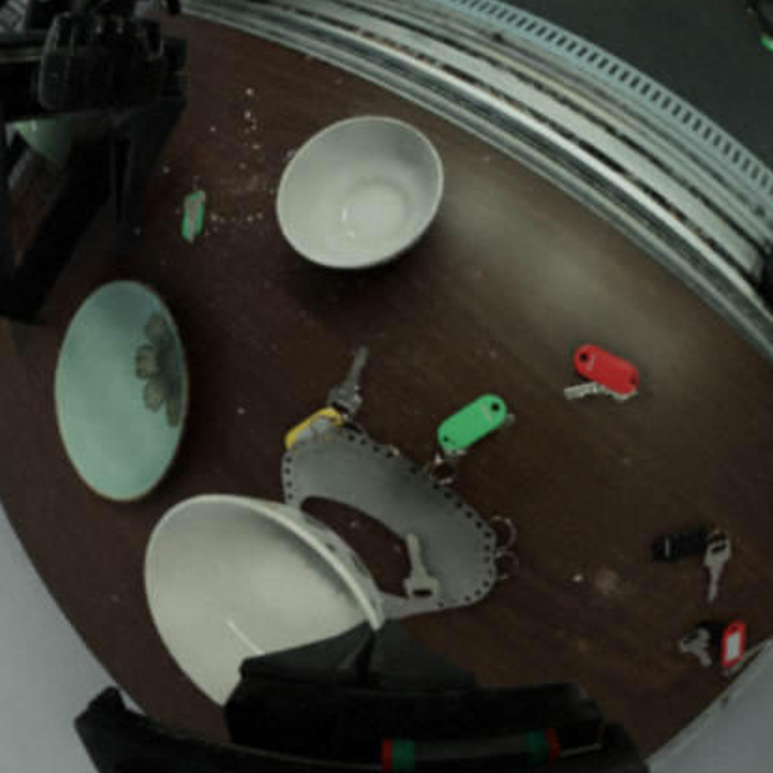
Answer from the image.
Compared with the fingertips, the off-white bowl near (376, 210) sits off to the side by 0.016 m to the left.
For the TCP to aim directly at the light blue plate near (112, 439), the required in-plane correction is 0.269 m to the left and 0.038 m up.
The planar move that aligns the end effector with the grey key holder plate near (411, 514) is 0.010 m to the right and 0.009 m up.
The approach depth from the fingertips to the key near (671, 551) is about 0.109 m.
